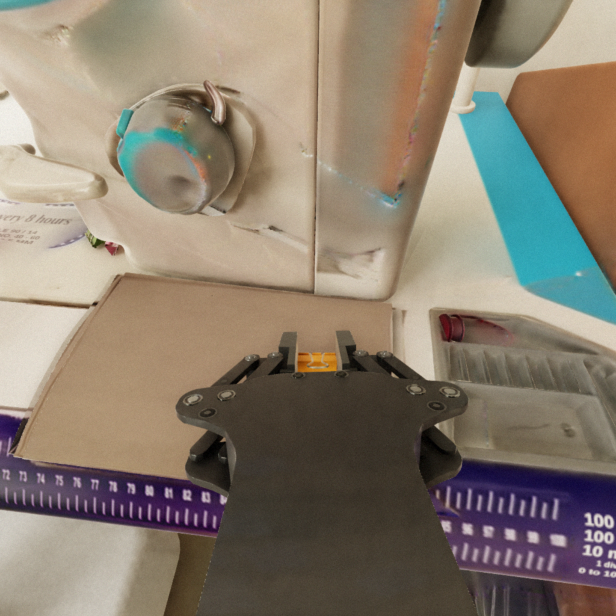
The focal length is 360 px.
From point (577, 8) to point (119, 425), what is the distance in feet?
2.02

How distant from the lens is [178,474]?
173 millimetres

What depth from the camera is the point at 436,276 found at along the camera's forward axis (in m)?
0.26

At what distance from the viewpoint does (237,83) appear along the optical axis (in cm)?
14.4

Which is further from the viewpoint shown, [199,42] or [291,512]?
[199,42]

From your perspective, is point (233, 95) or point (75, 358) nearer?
point (233, 95)

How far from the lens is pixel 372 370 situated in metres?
0.14

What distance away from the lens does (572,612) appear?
38.6 centimetres

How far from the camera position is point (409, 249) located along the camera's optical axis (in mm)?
280

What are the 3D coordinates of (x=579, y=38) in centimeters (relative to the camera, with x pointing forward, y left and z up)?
(43.0, -32.7, 32.5)

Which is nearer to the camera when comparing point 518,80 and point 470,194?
point 470,194

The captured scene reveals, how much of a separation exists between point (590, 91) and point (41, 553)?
0.91 meters

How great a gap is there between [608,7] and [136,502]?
2.154 ft

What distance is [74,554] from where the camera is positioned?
0.56m

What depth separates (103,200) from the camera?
208mm

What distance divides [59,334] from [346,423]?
0.22 metres

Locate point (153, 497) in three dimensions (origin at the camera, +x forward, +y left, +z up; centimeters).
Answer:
(18.3, 7.9, -9.8)
